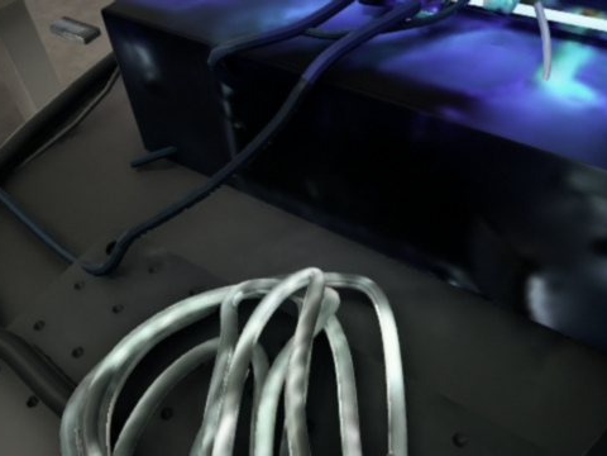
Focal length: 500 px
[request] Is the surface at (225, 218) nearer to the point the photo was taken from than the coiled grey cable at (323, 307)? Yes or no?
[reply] no
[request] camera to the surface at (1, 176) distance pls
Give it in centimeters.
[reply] 30.2 cm
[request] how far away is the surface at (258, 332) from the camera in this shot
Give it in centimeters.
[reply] 18.8 cm
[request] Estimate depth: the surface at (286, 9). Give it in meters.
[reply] 0.240 m
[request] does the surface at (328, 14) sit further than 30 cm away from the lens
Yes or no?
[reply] no
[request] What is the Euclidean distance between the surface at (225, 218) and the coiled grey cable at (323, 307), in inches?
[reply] 3.9 in
